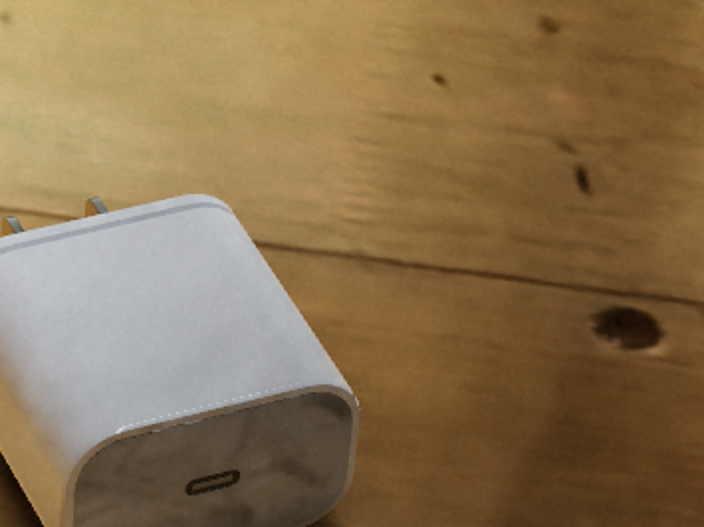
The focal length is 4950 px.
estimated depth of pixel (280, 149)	73.2 centimeters
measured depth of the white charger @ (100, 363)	65.1 centimeters
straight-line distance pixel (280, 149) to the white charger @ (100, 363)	8.9 centimeters
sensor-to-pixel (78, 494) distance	64.5 centimeters
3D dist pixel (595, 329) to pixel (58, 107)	9.0 centimeters
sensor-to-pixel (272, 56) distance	74.9 centimeters
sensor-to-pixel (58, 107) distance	73.5 centimeters
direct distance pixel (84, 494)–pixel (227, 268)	4.1 centimeters
